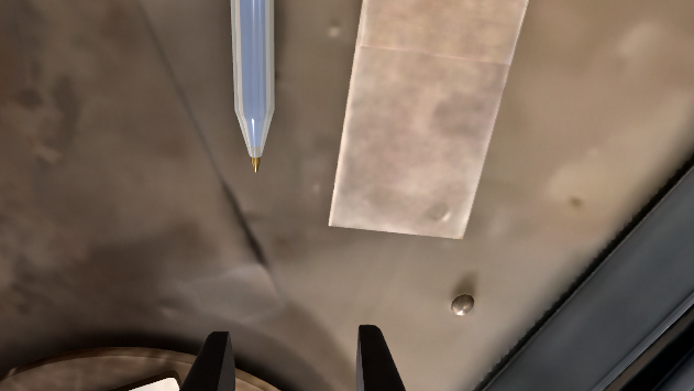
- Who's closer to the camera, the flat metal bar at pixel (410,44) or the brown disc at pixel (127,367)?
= flat metal bar
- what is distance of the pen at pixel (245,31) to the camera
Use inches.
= 6.4
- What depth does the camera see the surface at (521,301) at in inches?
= 8.5
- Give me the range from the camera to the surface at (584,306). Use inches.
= 8.3
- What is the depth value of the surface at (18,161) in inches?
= 7.4
